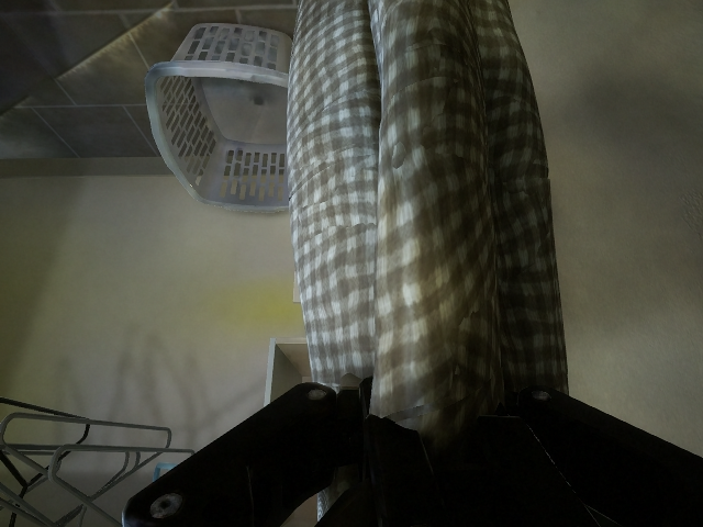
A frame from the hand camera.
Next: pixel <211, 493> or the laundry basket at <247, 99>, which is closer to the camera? pixel <211, 493>
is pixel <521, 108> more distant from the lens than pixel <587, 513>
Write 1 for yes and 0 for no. 1
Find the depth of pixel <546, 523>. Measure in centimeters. ~6.9 cm
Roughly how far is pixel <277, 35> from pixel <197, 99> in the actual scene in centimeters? ~36.0 cm
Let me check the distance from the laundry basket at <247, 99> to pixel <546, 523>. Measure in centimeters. ~141.5 cm
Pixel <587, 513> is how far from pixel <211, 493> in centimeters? ~6.7 cm
